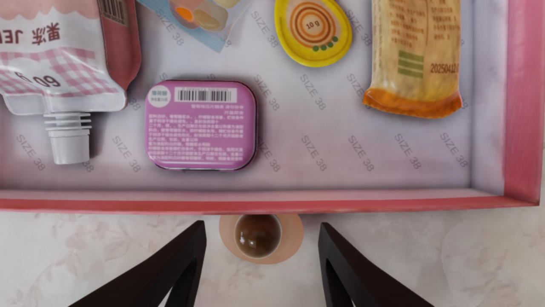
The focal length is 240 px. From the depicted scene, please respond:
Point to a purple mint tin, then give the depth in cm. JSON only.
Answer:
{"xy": [187, 137], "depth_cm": 12.3}

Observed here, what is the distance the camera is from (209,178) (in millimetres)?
138

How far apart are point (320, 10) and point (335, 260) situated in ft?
0.396

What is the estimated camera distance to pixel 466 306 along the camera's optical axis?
14.0cm

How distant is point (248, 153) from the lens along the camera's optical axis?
0.124 m

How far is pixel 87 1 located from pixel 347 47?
0.402ft

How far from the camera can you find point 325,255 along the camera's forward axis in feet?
0.313

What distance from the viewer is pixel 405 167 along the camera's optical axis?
0.455 ft

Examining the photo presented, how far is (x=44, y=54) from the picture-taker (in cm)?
10.5

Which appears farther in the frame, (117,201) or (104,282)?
(104,282)

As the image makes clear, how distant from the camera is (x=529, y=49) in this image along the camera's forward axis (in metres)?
0.112

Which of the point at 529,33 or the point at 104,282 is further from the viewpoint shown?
the point at 104,282

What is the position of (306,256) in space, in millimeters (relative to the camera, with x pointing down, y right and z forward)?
(60, 20, 140)

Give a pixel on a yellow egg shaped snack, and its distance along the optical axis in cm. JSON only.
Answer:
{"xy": [319, 31], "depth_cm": 12.4}

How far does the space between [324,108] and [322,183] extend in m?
0.044

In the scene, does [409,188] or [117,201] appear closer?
[117,201]

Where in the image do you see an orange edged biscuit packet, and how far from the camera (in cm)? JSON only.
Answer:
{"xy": [404, 88], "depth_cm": 11.7}

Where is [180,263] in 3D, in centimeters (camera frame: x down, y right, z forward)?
(3.6, -3.0, 7.9)

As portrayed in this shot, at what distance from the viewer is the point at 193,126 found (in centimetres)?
12.3

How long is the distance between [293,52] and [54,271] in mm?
185
